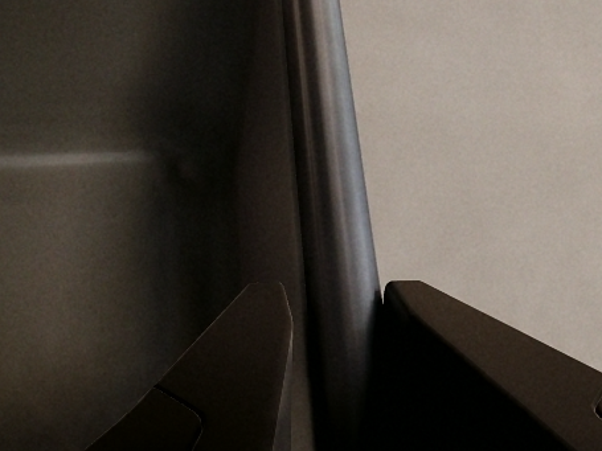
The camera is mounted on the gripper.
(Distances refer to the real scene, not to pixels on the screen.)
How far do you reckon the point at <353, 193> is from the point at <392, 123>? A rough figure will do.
13 cm.
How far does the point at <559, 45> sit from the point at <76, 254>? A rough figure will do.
12 cm.
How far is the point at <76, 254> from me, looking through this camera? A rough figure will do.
21 cm.
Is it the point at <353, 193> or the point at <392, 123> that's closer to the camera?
The point at <353, 193>.
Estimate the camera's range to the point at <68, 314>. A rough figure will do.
20 cm.
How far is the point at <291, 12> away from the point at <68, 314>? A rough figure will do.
9 cm.
